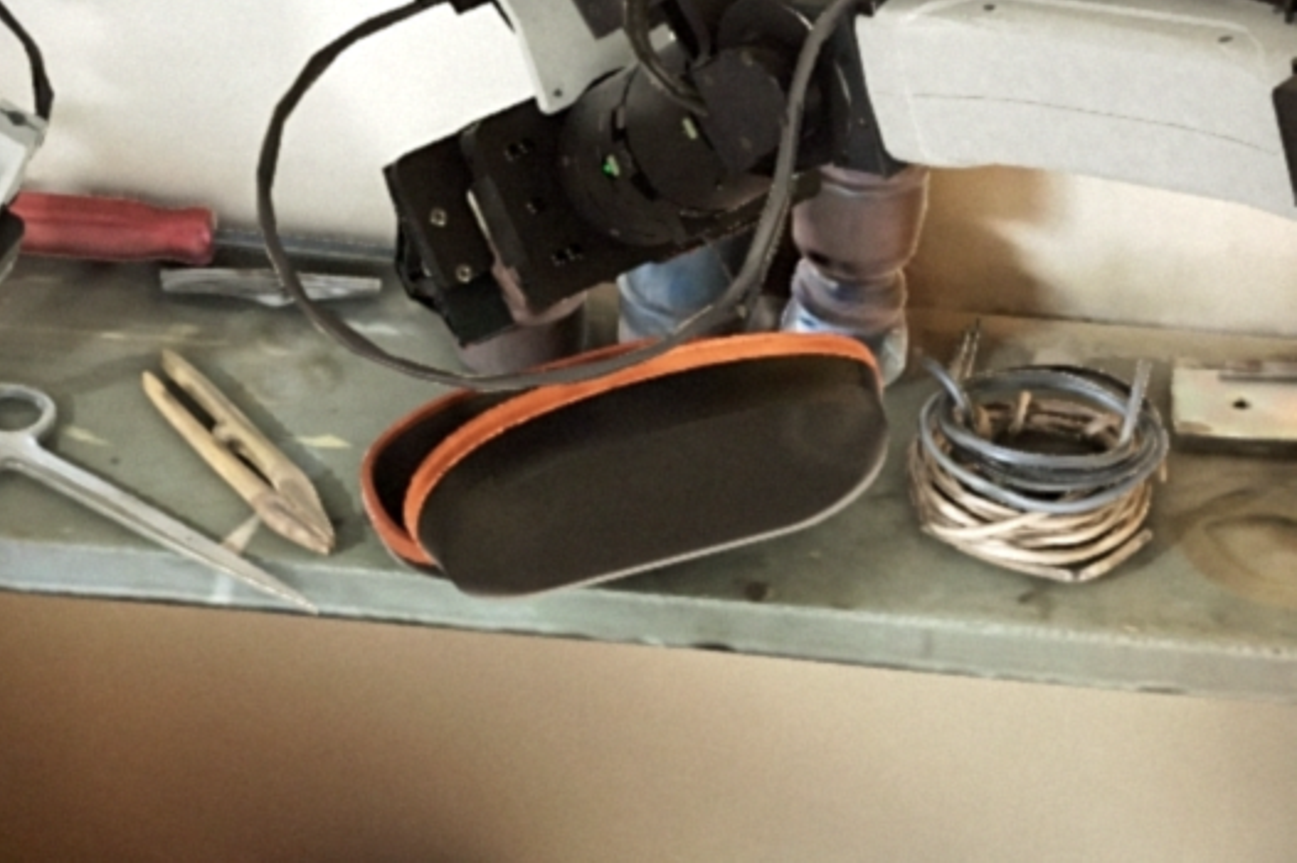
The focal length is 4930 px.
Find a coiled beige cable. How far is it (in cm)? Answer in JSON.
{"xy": [930, 506], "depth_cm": 184.2}
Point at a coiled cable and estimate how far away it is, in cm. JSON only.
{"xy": [1100, 474], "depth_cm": 181.6}
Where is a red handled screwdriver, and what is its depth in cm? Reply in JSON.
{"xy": [67, 228], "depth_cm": 195.8}
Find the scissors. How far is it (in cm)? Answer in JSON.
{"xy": [166, 531], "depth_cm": 184.0}
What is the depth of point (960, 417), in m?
1.872
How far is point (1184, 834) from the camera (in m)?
2.092
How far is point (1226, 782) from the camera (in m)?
2.072
